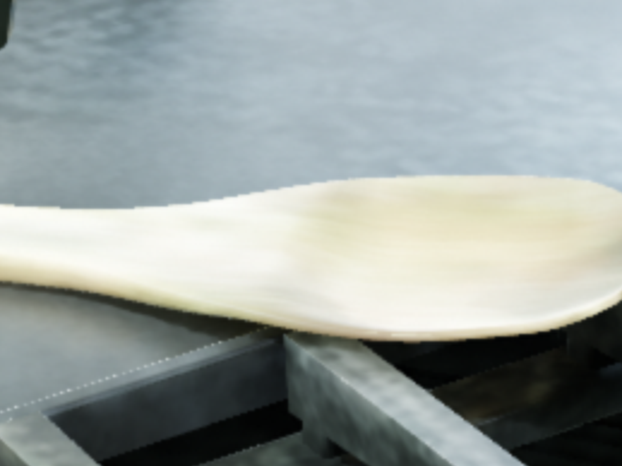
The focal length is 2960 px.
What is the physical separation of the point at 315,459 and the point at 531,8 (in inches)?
6.66

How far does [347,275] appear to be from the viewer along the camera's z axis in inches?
20.94

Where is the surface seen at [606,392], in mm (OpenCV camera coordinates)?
(54, 29, 543)

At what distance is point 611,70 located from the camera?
0.62 metres

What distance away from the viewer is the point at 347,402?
0.50 m

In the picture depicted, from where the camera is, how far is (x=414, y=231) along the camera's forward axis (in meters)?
0.55

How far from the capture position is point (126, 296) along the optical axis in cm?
53.0

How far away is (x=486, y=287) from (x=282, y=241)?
0.131ft

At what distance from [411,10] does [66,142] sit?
97 mm

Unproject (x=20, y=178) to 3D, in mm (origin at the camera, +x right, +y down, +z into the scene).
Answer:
(-57, -11, 579)

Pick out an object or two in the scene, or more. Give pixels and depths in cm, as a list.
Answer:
- wooden spoon (536, 243): 53.7 cm

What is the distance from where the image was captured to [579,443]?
1.899 ft

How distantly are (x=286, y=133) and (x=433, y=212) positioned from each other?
0.06 meters

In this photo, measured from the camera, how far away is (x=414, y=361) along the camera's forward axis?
1.992 feet

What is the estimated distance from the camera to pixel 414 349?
1.759ft
